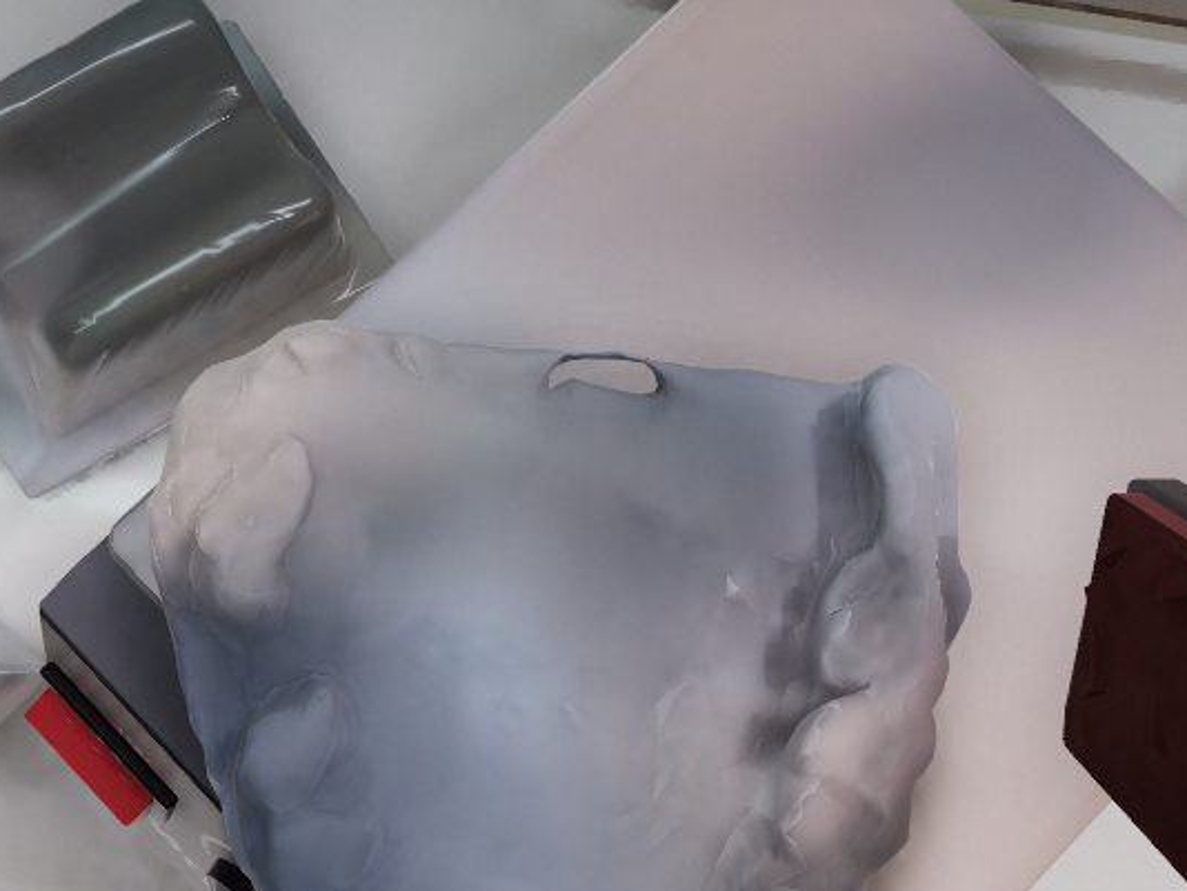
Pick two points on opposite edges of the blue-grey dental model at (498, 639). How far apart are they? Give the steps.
True span ~ 6.5 cm
Opposite edges: (173, 639), (953, 639)
Span in the image = 953 - 173 = 780 px
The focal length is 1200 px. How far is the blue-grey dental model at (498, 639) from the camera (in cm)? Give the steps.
Distance = focal length * true span / span in the image = 1200 * 6.5 / 780 = 10.0 cm
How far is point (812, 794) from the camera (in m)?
0.10
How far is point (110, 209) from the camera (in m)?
0.19
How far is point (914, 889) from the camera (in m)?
0.11
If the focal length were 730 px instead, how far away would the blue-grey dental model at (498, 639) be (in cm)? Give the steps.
Distance = focal length * true span / span in the image = 730 * 6.5 / 780 = 6.1 cm
